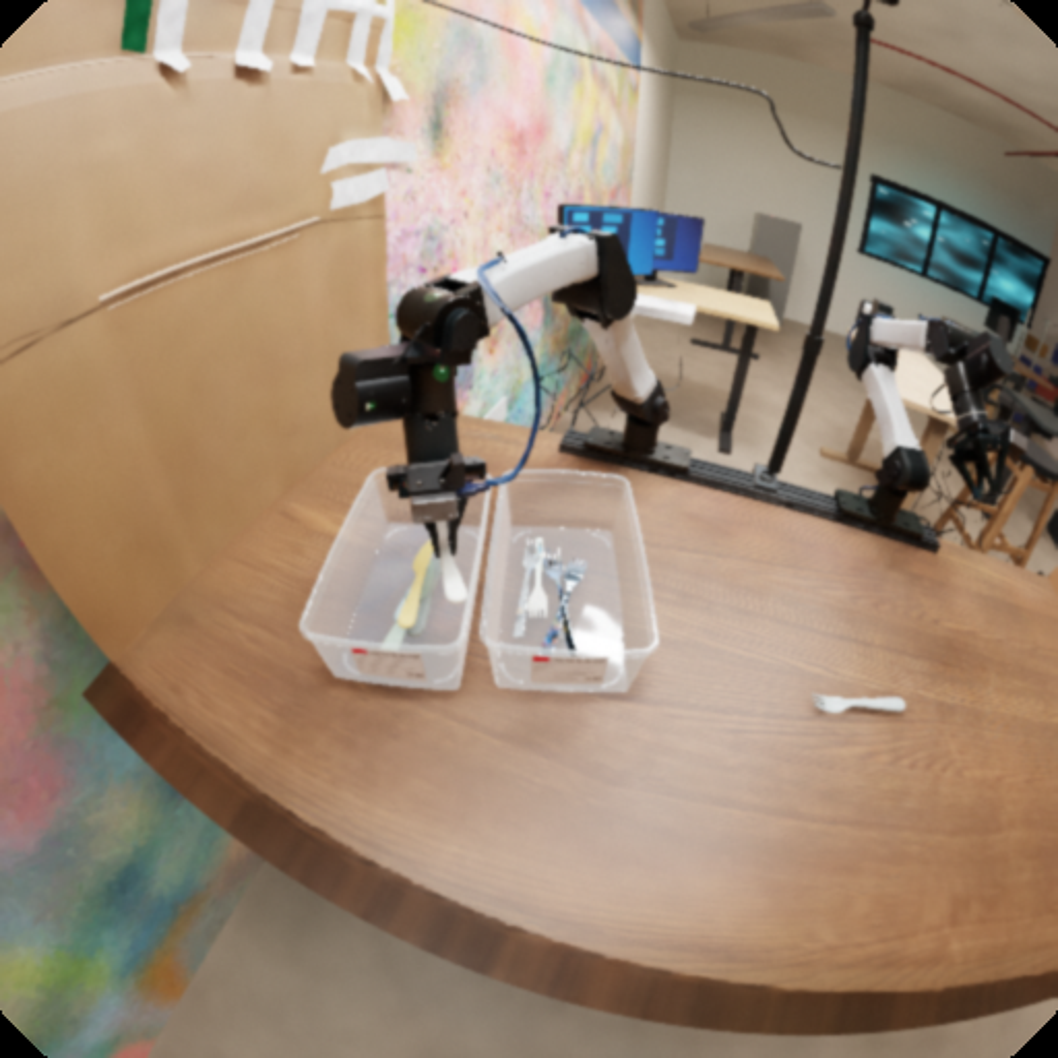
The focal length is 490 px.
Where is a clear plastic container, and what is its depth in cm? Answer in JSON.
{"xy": [587, 519], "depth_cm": 75.0}
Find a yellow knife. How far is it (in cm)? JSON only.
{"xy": [408, 608], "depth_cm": 59.4}
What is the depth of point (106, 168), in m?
0.300
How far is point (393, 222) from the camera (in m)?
0.871
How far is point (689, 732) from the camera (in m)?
0.502
